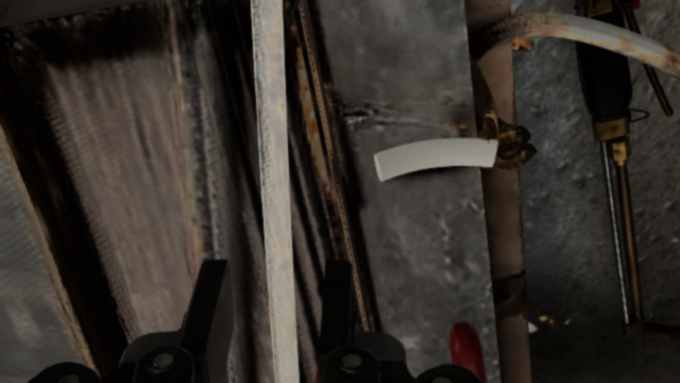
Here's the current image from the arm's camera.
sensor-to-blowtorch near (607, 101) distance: 75.4 cm
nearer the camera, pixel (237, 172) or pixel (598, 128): pixel (237, 172)
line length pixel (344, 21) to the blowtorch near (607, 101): 64.0 cm
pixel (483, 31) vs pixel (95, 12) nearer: pixel (95, 12)
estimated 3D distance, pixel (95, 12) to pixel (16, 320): 11.6 cm
